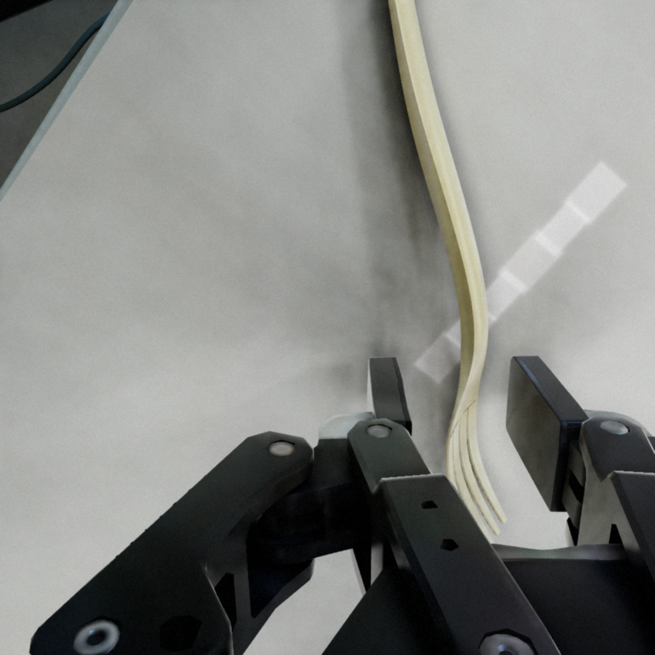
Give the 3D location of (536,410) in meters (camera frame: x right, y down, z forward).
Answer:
(0.047, 0.019, 0.148)

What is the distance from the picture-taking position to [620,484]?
101 millimetres

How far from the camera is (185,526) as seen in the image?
99 millimetres

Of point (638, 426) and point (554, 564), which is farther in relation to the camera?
point (638, 426)

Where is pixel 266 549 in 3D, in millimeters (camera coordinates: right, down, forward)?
(-11, 41, 122)

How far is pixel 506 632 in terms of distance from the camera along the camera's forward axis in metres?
0.074

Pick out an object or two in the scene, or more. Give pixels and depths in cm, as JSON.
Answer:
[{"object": "cream fork", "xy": [416, 96], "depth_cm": 14.5}]

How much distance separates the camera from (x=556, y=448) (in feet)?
0.446

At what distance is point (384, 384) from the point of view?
0.151 meters

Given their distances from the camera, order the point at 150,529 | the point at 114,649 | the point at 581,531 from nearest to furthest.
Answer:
the point at 114,649 → the point at 150,529 → the point at 581,531

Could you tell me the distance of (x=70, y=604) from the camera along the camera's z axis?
8.4cm

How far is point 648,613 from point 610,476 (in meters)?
0.024

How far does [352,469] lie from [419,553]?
3.8cm

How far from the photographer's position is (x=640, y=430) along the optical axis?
0.124 metres

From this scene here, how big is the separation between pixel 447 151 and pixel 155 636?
0.393ft

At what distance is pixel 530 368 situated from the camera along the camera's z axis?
159 mm

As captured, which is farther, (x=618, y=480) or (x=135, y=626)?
(x=618, y=480)
